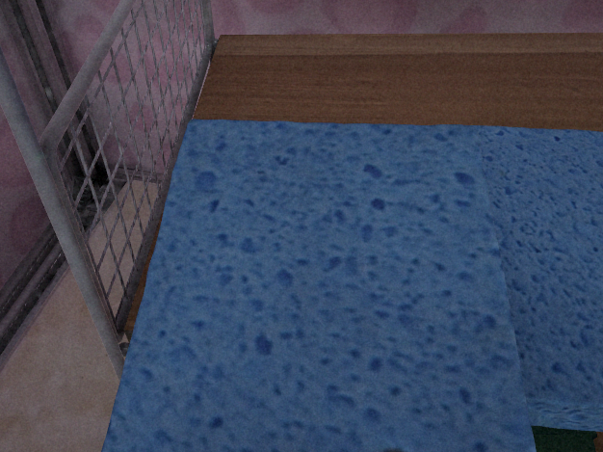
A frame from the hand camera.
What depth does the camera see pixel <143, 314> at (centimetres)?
Roughly 11 cm.
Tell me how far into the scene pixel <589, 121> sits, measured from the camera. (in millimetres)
Maybe 244 mm.
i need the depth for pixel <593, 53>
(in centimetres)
28 cm, roughly.
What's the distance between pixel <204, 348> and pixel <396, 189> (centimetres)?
approx 6 cm
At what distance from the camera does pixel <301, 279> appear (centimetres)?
The depth is 12 cm.
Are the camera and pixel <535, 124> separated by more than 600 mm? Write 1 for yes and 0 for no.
0
